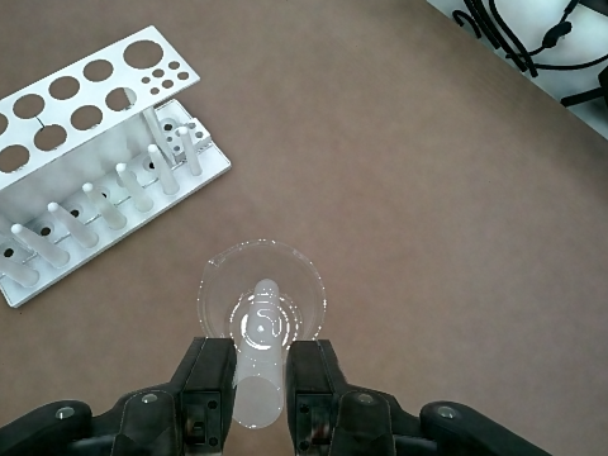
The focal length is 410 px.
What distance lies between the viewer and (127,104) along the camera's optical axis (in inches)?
16.11

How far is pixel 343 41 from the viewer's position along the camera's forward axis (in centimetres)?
46.3

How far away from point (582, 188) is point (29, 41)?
1.955 ft

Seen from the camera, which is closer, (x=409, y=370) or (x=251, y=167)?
(x=409, y=370)

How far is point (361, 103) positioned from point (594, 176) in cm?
23.1

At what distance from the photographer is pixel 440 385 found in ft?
1.078

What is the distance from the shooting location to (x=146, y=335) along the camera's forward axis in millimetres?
323

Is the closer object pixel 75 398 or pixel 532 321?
pixel 75 398

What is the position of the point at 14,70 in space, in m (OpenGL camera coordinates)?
(-0.314, 0.171, -0.416)

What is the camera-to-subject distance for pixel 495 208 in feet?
1.294

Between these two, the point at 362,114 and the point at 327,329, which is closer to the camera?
the point at 327,329

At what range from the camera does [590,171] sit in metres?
0.411

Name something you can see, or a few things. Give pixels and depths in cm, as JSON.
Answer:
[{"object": "white test tube rack", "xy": [72, 242], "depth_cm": 34.3}, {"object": "translucent test tube", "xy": [260, 374], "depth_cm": 12.7}]

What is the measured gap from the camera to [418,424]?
0.101 metres

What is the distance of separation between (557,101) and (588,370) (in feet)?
0.843

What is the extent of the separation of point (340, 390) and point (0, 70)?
0.501 meters

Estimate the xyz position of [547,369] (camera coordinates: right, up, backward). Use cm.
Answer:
(19.3, -11.3, -34.1)

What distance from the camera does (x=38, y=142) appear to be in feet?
1.260
